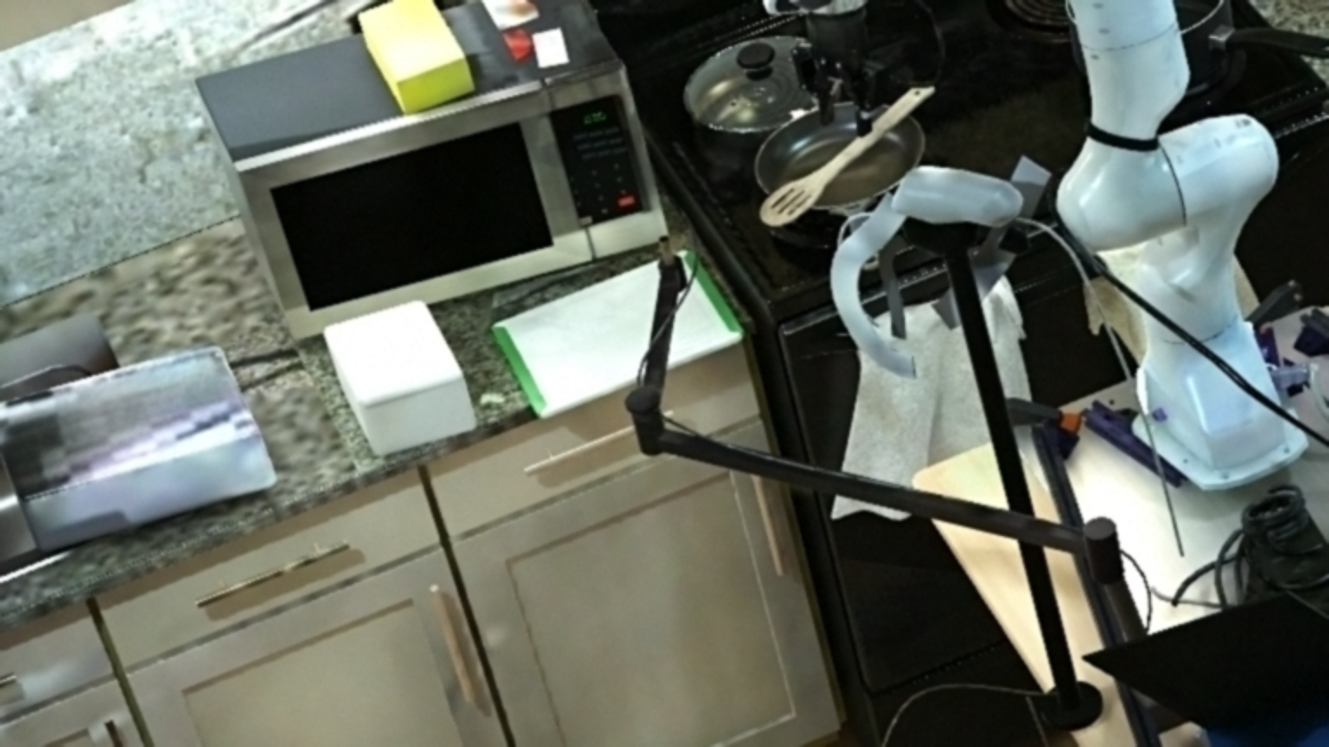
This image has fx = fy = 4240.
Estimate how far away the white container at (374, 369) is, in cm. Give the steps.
Real size ≈ 18.1 cm
Edge pixels: (379, 311), (423, 444)
Apparent size = √((423 − 379)² + (444 − 311)²) = 140 px
Distance = focal length × real size ÷ apparent size = 4240 × 18.1 ÷ 140 = 548.2 cm
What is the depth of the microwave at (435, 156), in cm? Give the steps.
Real size ≈ 50.9 cm
Edge pixels: (239, 210), (634, 103)
Apparent size = √((634 − 239)² + (210 − 103)²) = 409 px
Distance = focal length × real size ÷ apparent size = 4240 × 50.9 ÷ 409 = 527.7 cm
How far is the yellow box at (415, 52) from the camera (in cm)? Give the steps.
Real size ≈ 10.3 cm
Edge pixels: (380, 70), (452, 34)
Apparent size = √((452 − 380)² + (70 − 34)²) = 80 px
Distance = focal length × real size ÷ apparent size = 4240 × 10.3 ÷ 80 = 545.9 cm
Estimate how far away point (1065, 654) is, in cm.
468.1
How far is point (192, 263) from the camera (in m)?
5.593
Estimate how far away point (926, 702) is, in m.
5.653
